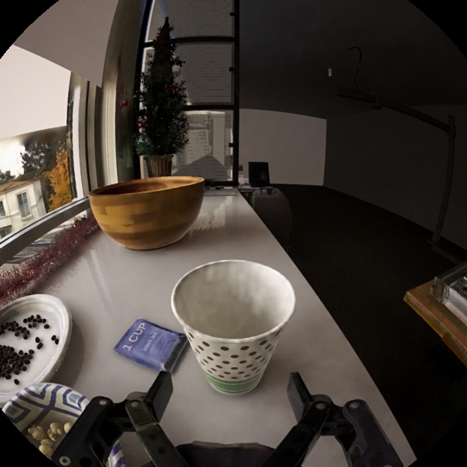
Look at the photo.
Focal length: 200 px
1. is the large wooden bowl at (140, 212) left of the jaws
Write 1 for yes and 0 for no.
1
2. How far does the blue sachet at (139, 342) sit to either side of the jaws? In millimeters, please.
Close to 110 mm left.
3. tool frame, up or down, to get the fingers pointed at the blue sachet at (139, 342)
It's down.
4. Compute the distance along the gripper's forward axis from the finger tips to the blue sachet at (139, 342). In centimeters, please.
Roughly 7.3 cm ahead of the tips.
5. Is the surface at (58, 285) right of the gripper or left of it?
Looks like left.
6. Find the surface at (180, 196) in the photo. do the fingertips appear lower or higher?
In the photo, the fingertips appear lower than the surface at (180, 196).
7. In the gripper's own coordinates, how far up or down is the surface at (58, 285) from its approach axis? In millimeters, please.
It's 12 mm up in the gripper's frame.
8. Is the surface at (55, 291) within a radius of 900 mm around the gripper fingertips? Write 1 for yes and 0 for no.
1
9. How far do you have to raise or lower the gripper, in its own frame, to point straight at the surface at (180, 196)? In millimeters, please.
It's 194 mm up.
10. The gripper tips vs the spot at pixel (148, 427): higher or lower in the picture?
In the picture, the gripper tips appear higher than the spot at pixel (148, 427).
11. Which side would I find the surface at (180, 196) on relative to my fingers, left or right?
Left, that's it.
